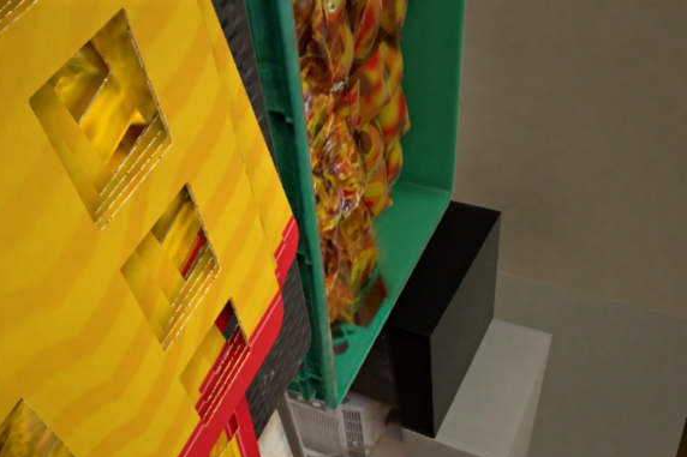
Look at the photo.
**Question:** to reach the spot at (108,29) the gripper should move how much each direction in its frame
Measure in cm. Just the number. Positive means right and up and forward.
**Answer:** (-4.9, 2.5, 13.1)

